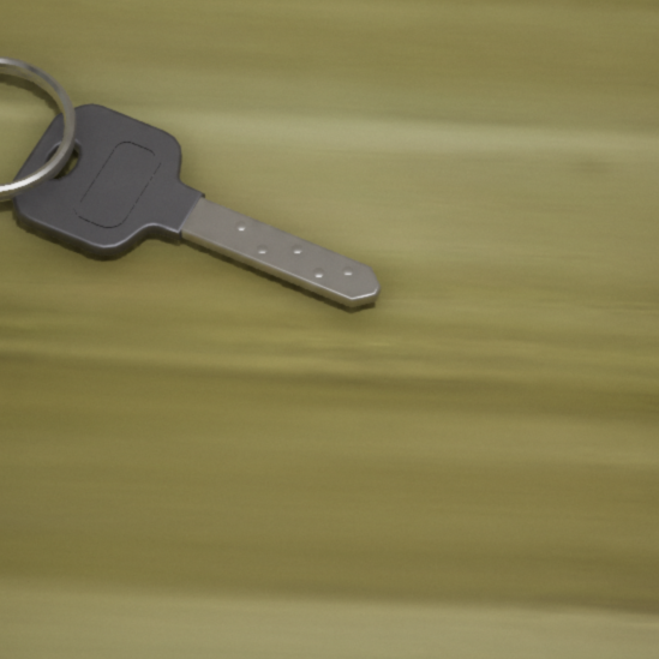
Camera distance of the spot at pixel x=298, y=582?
Approximately 42.6 centimeters
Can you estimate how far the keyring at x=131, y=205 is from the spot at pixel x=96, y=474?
Approximately 4.8 centimeters
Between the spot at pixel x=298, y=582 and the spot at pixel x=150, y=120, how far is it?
Approximately 8.9 centimeters
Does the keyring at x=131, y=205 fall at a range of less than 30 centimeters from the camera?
No
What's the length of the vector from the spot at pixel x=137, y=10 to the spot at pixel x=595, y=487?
Approximately 11.8 centimeters
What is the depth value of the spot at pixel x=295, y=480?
Approximately 43.5 centimeters
